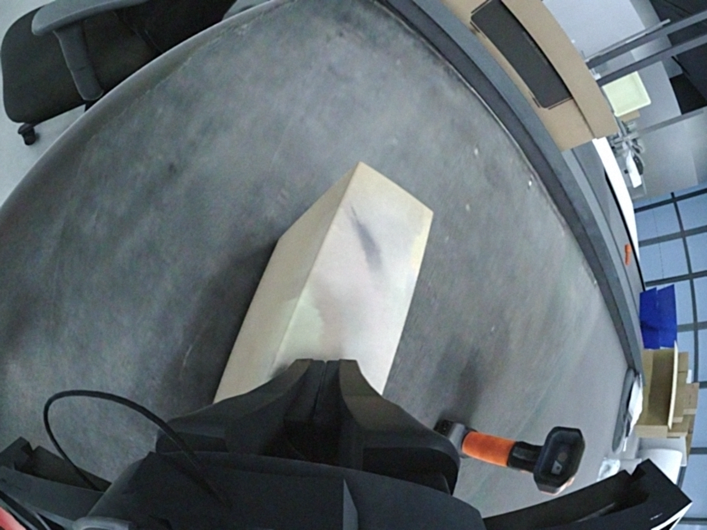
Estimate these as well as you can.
**Question:** Of the spot at (102, 303) and the spot at (184, 514), which one is farther from the camera?
**Answer:** The spot at (102, 303)

**Question:** Range to the spot at (164, 51)? No need to be exact.
**Answer:** 56 cm

**Question:** From this vantage point, how far off is the spot at (295, 428)? No need to be exact.
**Answer:** 7 cm

**Question:** Can you measure the spot at (164, 51) to the spot at (295, 428)? No need to be exact.
**Answer:** 90 cm

**Question:** depth from camera for the spot at (237, 227)
No need to be exact.
**Answer:** 26 cm

